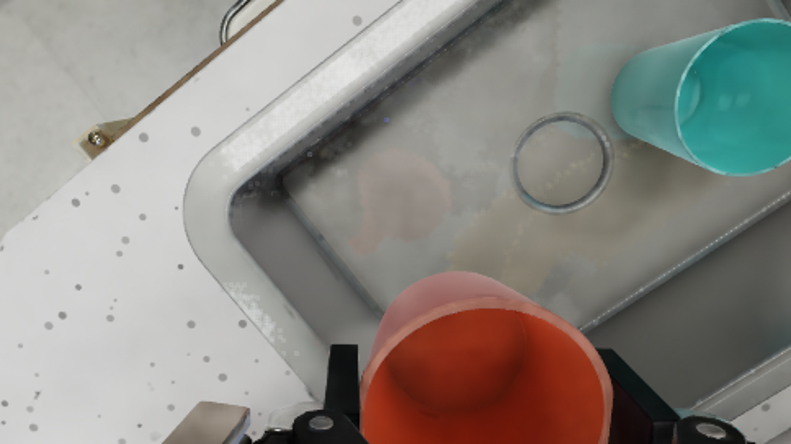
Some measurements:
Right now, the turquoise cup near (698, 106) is 6.8 inches from the gripper tips.
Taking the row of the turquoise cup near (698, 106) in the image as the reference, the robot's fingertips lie below it.
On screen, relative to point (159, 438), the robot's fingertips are higher.
